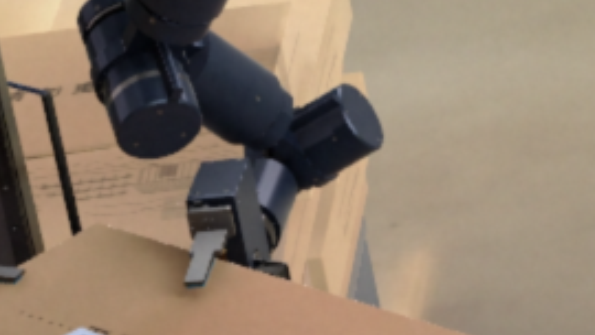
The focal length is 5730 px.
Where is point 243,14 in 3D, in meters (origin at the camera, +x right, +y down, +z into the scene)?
(-0.057, -0.161, 6.009)

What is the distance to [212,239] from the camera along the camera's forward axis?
478.0 centimetres

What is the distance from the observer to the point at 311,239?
6013mm

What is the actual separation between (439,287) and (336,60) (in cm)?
46.2

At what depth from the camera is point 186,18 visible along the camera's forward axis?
4.678 meters

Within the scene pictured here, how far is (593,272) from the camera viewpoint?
21.352ft

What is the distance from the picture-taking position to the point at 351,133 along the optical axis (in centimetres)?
495.6

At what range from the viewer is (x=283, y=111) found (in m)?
4.930

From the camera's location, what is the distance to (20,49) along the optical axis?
6030mm

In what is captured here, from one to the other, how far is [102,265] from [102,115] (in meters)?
1.029

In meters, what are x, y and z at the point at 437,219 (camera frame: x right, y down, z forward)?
(0.164, 0.061, 6.716)

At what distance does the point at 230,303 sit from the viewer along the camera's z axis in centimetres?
470.2

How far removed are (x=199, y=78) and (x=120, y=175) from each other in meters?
0.856

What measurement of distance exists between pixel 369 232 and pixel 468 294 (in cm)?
23.9

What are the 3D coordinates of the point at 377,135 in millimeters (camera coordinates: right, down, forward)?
(70, -28, 4991)

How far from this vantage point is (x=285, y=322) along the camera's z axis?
4650 millimetres
